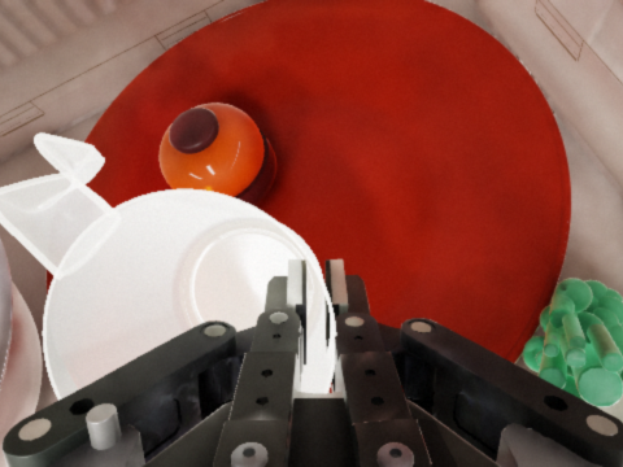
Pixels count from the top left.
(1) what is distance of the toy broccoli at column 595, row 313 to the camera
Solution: approx. 18.5 cm
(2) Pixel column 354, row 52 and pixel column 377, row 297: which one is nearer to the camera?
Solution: pixel column 377, row 297
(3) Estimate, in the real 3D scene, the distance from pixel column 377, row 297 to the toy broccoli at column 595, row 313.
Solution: approx. 8.9 cm
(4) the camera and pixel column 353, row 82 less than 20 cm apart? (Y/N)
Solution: N
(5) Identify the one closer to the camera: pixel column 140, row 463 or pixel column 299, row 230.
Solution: pixel column 140, row 463
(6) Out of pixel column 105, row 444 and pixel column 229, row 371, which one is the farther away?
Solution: pixel column 229, row 371
